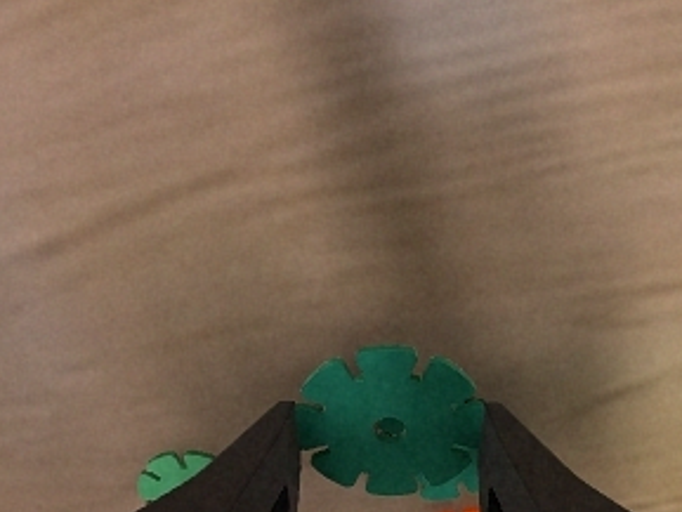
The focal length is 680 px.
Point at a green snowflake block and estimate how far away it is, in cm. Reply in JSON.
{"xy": [442, 425], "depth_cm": 11.3}
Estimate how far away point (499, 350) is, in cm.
14.2
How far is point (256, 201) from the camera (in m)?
0.126
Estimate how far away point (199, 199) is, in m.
0.126
